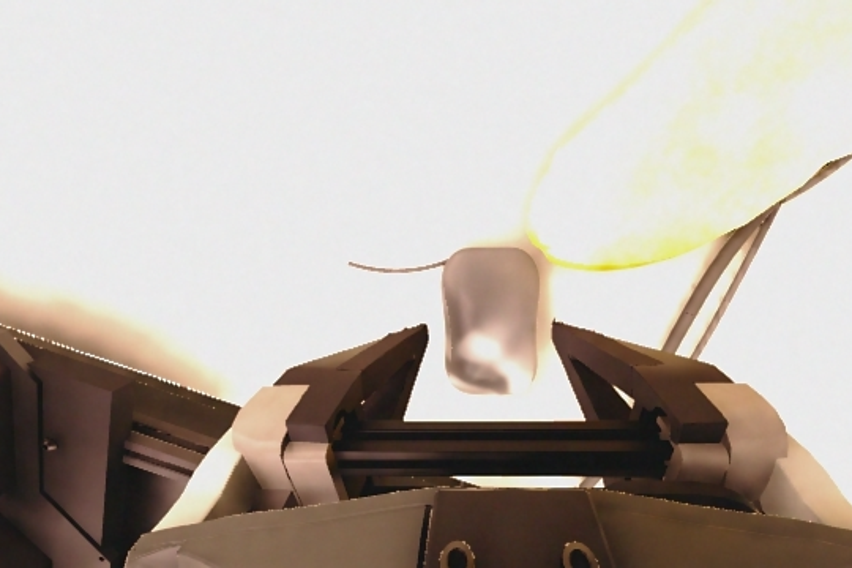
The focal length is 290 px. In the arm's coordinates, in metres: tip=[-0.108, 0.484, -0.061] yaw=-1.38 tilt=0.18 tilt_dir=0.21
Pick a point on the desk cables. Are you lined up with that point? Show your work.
Desk cables: at (685, 314)
Spot straight below the gripper: (489, 328)
Offset right in the image ≈ 0.126 m
Offset up in the image ≈ -0.004 m
Image right, in the arm's axes = (cos(yaw), sin(yaw)) = (cos(-1.38), sin(-1.38)) = (0.190, -0.982)
Image up, in the arm's axes = (-sin(yaw), cos(yaw)) = (0.982, 0.190)
Move = offset right × image right + offset up × image up = 0.126 × (0.190, -0.982) + (-0.004) × (0.982, 0.190) = (0.020, -0.124) m
New position = tip + move = (-0.108, 0.484) + (0.020, -0.124) = (-0.088, 0.360) m
Length of the move = √(0.020² + (-0.124)²) = 0.126 m
Lined up (within 0.02 m)? 0.126 ≥ 0.02, so no
